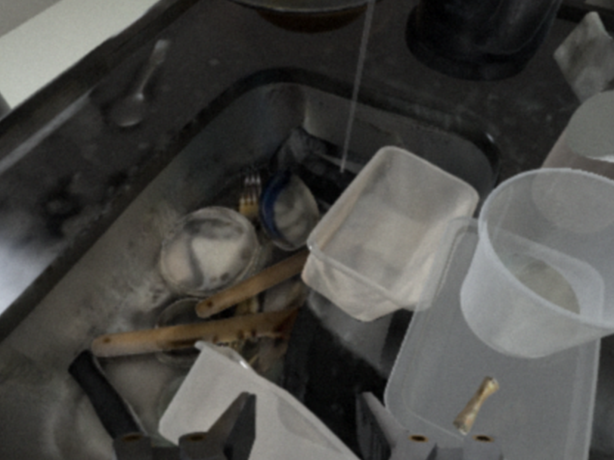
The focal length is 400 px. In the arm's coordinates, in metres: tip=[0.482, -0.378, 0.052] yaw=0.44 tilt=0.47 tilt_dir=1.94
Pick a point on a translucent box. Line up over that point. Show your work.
Translucent box: at (406, 210)
Where the gripper would land: (299, 442)
Gap right in the image ≈ 0.122 m
Gap up in the image ≈ 0.243 m
Image right, in the arm's axes = (cos(yaw), sin(yaw)) = (cos(0.44), sin(0.44)) = (0.905, 0.426)
Image up, in the arm's axes = (-sin(yaw), cos(yaw)) = (-0.426, 0.905)
Move = gap right * image right + gap up * image up = 0.122 * (0.905, 0.426) + 0.243 * (-0.426, 0.905) = (0.007, 0.272) m
Target = tip + move = (0.482, -0.378) + (0.007, 0.272) = (0.489, -0.106) m
Distance to move = sqrt(0.007^2 + 0.272^2) = 0.272 m
Lined up to begin with (within 0.02 m)? 0.272 >= 0.02, so no
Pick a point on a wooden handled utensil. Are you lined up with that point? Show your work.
Wooden handled utensil: at (118, 348)
Where the gripper would land: (299, 442)
Gap right in the image ≈ -0.164 m
Gap up in the image ≈ 0.082 m
Image right, in the arm's axes = (cos(yaw), sin(yaw)) = (cos(0.44), sin(0.44)) = (0.905, 0.426)
Image up, in the arm's axes = (-sin(yaw), cos(yaw)) = (-0.426, 0.905)
Move = gap right * image right + gap up * image up = -0.164 * (0.905, 0.426) + 0.082 * (-0.426, 0.905) = (-0.183, 0.004) m
Target = tip + move = (0.482, -0.378) + (-0.183, 0.004) = (0.299, -0.374) m
Distance to move = sqrt((-0.183)^2 + 0.004^2) = 0.183 m
Lined up (within 0.02 m)? 0.183 >= 0.02, so no
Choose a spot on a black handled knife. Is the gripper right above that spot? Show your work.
Black handled knife: at (80, 369)
Where the gripper would land: (299, 442)
Gap right in the image ≈ -0.197 m
Gap up in the image ≈ 0.065 m
Image right, in the arm's axes = (cos(yaw), sin(yaw)) = (cos(0.44), sin(0.44)) = (0.905, 0.426)
Image up, in the arm's axes = (-sin(yaw), cos(yaw)) = (-0.426, 0.905)
Move = gap right * image right + gap up * image up = -0.197 * (0.905, 0.426) + 0.065 * (-0.426, 0.905) = (-0.206, -0.025) m
Target = tip + move = (0.482, -0.378) + (-0.206, -0.025) = (0.276, -0.403) m
Distance to move = sqrt((-0.206)^2 + (-0.025)^2) = 0.208 m
Lined up (within 0.02 m)? 0.208 >= 0.02, so no
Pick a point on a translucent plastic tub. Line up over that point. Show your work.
Translucent plastic tub: at (595, 238)
Where the gripper would land: (299, 442)
Gap right in the image ≈ 0.195 m
Gap up in the image ≈ 0.113 m
Image right, in the arm's axes = (cos(yaw), sin(yaw)) = (cos(0.44), sin(0.44)) = (0.905, 0.426)
Image up, in the arm's axes = (-sin(yaw), cos(yaw)) = (-0.426, 0.905)
Move = gap right * image right + gap up * image up = 0.195 * (0.905, 0.426) + 0.113 * (-0.426, 0.905) = (0.128, 0.185) m
Target = tip + move = (0.482, -0.378) + (0.128, 0.185) = (0.610, -0.193) m
Distance to move = sqrt(0.128^2 + 0.185^2) = 0.225 m
Lined up to begin with (within 0.02 m)? 0.225 >= 0.02, so no
